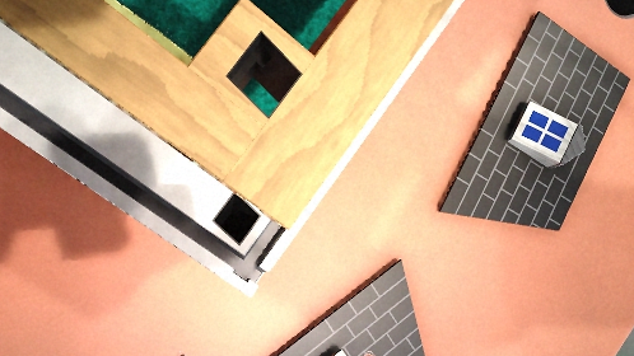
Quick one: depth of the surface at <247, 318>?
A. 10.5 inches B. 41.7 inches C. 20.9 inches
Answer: A.
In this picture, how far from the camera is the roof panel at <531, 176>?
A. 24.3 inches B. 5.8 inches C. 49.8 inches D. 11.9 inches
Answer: D.
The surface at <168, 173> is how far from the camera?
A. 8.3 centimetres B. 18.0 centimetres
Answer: B.
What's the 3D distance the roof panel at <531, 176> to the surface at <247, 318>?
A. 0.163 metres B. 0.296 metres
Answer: A.
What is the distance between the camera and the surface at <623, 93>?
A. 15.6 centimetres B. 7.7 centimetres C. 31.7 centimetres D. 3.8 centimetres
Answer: C.
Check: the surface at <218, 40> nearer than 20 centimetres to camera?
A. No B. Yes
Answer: B.
